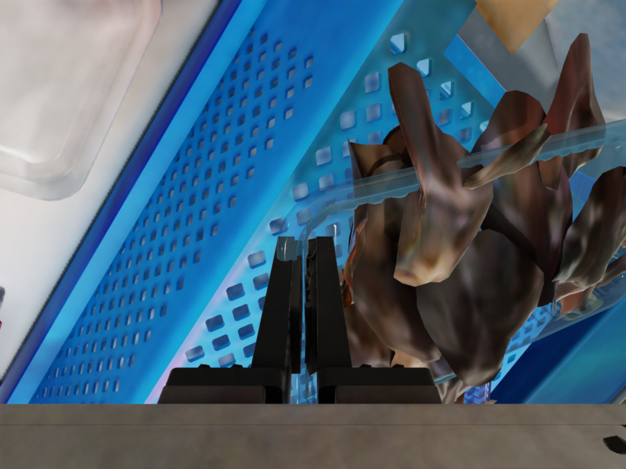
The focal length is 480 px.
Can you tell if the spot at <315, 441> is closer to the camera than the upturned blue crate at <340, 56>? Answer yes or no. yes
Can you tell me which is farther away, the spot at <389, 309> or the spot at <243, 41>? the spot at <243, 41>
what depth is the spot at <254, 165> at 29.6 cm
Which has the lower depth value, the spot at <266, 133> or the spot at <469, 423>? the spot at <469, 423>
